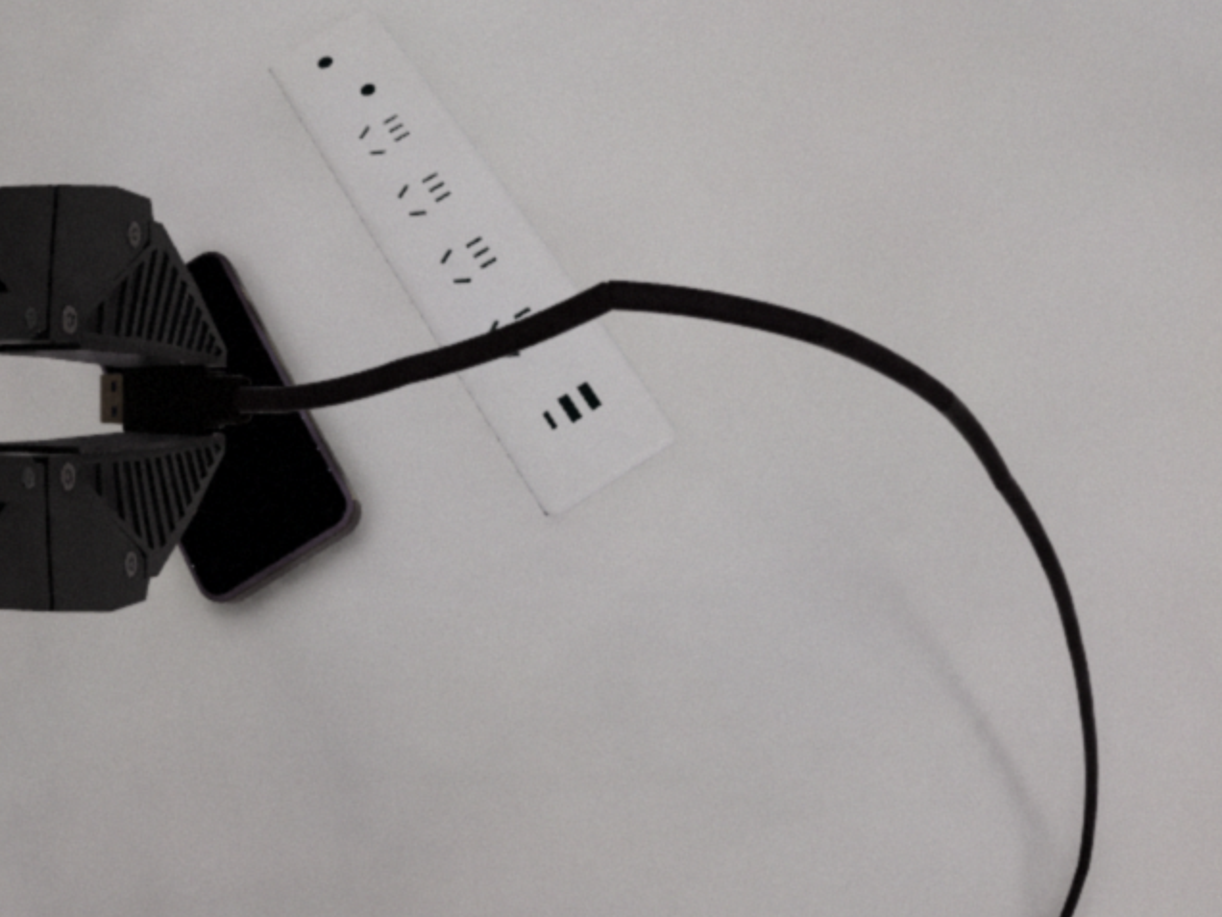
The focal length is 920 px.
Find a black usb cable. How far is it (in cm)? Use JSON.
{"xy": [296, 398], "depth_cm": 17.5}
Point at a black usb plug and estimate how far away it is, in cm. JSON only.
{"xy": [189, 396], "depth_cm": 18.7}
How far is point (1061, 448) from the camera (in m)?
0.357
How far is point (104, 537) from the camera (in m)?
0.143
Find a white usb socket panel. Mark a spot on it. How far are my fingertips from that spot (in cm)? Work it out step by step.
Where the fingertips would meet: pixel (170, 400), depth ≈ 19.8 cm
White usb socket panel: pixel (483, 258), depth ≈ 40.3 cm
Ahead = object depth - fingertip depth = 40.3 - 19.8 = 20.5 cm
Right of the fingertips ≈ 6.2 cm
Down from the fingertips ≈ -6.9 cm
Distance = sqrt(ahead^2 + right^2 + down^2) = sqrt(20.5^2 + 6.2^2 + (-6.9)^2) = 22.5 cm
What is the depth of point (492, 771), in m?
0.347
